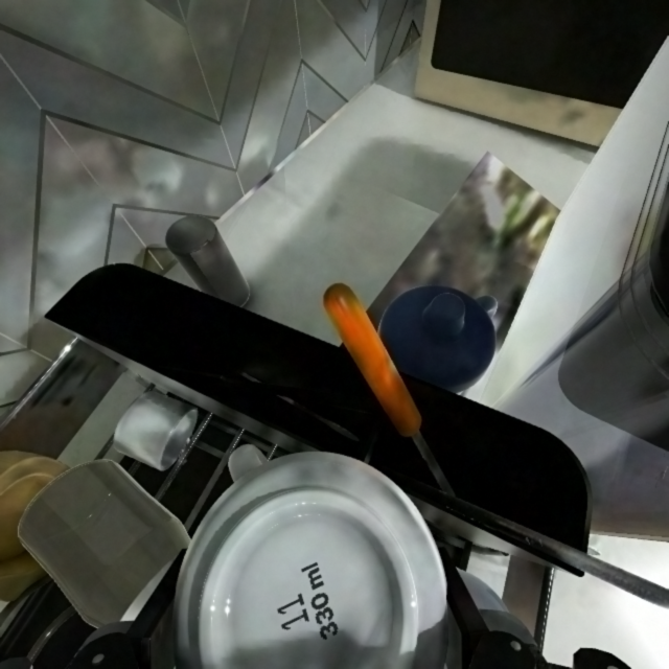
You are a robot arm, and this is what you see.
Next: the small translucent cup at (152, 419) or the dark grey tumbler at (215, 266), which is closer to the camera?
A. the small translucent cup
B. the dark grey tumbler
A
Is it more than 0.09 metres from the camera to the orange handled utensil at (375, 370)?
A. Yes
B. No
A
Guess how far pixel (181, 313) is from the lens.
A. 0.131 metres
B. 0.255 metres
B
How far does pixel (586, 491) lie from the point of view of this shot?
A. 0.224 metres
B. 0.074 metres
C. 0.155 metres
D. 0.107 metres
C
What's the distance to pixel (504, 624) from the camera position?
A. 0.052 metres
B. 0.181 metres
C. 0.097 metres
C
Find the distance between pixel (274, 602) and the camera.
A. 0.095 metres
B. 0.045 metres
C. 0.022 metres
A
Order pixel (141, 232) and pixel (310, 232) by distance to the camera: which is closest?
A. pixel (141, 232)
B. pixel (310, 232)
A
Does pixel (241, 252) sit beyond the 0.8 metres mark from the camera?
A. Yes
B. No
B
